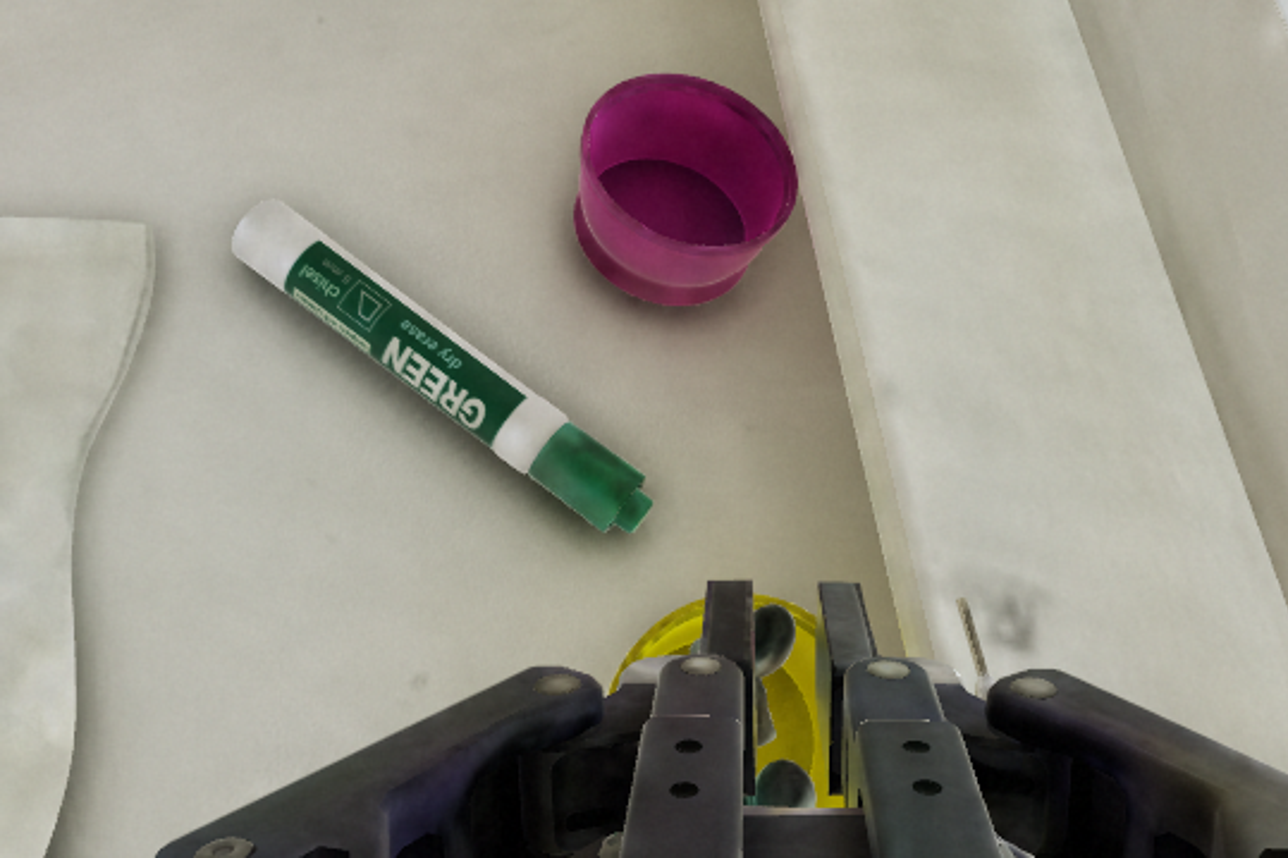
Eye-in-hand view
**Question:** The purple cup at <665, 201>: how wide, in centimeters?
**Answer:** I'd estimate 6 cm.

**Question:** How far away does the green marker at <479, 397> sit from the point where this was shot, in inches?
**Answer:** The camera is 12 in from the green marker at <479, 397>.

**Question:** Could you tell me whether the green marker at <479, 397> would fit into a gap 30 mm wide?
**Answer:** yes

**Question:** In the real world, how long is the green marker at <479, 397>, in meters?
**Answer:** I'd say 0.09 m.

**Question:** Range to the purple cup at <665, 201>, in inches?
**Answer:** 14 in from the camera.

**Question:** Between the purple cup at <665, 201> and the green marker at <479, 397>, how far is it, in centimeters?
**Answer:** Roughly 9 cm in a straight line.

